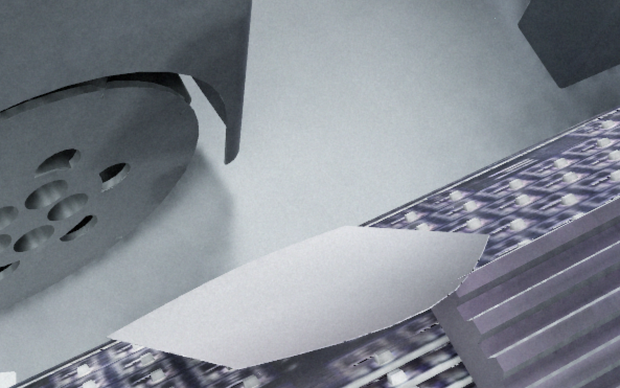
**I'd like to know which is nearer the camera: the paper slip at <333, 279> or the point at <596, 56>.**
paper slip at <333, 279>

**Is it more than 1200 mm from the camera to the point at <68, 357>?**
No

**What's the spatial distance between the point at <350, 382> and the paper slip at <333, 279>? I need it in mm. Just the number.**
30

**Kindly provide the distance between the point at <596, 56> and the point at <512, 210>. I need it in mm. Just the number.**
302

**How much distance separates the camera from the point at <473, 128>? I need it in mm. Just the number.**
578

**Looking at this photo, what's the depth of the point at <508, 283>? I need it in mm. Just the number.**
215

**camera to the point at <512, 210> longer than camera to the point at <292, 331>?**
Yes

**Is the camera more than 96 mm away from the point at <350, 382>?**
Yes

